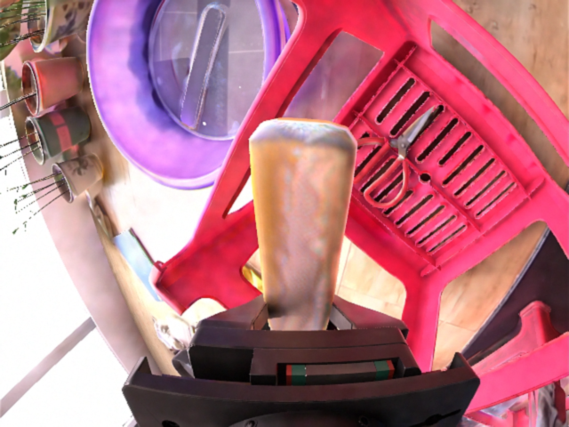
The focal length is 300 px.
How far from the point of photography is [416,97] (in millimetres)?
334

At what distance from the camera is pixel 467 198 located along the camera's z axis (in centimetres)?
35.9

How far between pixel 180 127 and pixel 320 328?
48.1cm

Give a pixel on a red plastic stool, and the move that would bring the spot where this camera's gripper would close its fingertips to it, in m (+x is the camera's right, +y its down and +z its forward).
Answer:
(199,261), offset (-0.095, -0.001, 0.131)

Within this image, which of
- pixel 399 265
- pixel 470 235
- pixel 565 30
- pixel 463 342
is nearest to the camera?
pixel 565 30

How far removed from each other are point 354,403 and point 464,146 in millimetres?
368

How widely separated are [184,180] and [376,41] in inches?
12.18

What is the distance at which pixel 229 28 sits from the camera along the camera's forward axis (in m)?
0.38

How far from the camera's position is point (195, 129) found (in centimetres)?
50.2

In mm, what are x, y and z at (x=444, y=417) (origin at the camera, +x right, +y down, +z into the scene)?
(48, 62, 65)

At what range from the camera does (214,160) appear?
1.374 ft

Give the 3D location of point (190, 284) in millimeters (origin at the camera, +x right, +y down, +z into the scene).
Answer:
(-93, 70, 278)

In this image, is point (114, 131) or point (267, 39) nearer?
point (267, 39)

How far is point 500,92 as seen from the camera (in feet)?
0.93

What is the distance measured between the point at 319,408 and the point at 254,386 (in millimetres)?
17

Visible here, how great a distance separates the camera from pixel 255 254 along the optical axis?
0.63 meters

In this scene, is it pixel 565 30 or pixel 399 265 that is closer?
pixel 565 30

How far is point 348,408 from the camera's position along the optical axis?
6.2 centimetres

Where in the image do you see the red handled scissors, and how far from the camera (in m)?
[416,126], 0.331 m
